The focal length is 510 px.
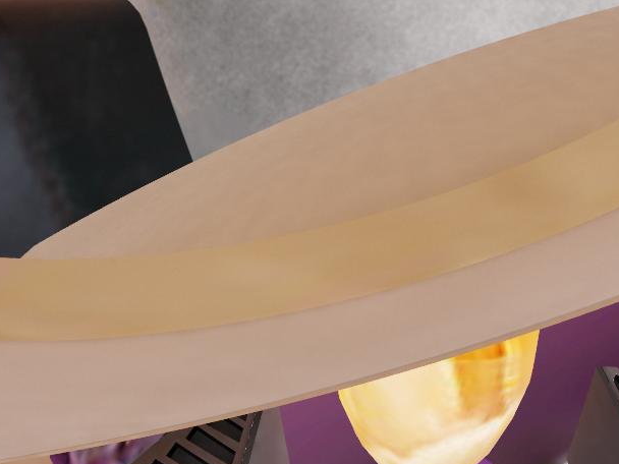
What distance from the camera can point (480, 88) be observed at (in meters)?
0.10

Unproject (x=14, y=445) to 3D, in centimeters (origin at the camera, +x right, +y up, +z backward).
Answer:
(-2.8, -1.9, -4.0)

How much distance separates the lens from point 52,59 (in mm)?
331

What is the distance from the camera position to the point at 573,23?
128 millimetres

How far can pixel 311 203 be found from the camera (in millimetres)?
76

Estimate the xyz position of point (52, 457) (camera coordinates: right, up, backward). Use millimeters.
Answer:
(-71, -59, -118)

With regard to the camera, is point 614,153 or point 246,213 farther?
point 246,213

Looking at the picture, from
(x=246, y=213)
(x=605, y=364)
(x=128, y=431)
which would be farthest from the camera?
(x=605, y=364)

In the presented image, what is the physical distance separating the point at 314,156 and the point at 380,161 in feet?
0.08

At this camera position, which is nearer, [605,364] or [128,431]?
[128,431]

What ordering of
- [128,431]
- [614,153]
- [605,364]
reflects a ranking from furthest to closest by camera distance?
1. [605,364]
2. [128,431]
3. [614,153]

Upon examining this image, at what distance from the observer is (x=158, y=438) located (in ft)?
0.41

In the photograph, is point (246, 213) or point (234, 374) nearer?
point (234, 374)

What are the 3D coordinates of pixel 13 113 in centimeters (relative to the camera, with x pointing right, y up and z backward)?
(-20.1, 8.0, -30.3)

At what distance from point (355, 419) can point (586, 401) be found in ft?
0.15

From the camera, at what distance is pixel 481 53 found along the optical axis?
13.5 centimetres

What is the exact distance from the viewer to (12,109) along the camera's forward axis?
0.30 metres

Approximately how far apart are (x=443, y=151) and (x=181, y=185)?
91 millimetres

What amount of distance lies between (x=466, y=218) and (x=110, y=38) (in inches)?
18.39

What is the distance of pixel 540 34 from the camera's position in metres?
0.13

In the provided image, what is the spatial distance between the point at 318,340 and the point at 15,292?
0.01m

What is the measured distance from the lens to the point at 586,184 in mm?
19

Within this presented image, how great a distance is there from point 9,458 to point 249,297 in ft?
0.17
